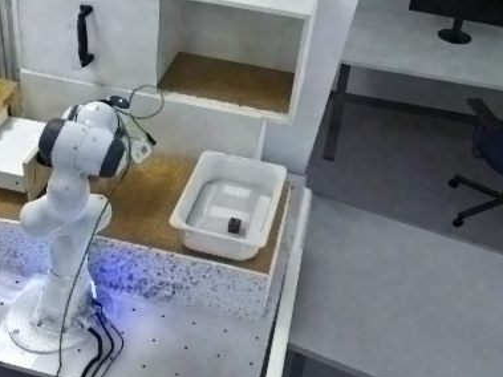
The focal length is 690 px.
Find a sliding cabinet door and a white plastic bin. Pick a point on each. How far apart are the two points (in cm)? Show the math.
Sliding cabinet door: pixel (124, 43), depth ≈ 232.4 cm
White plastic bin: pixel (222, 181), depth ≈ 239.2 cm
Difference in the image plane ≈ 57.5 cm
Depth difference = 239.2 - 232.4 = 6.8 cm
Straight-line distance = sqrt(difference in the image plane^2 + depth difference^2) = sqrt(57.5^2 + 6.8^2) = 57.9 cm
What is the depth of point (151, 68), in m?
2.347
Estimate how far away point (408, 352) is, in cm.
206.7
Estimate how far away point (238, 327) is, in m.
2.105
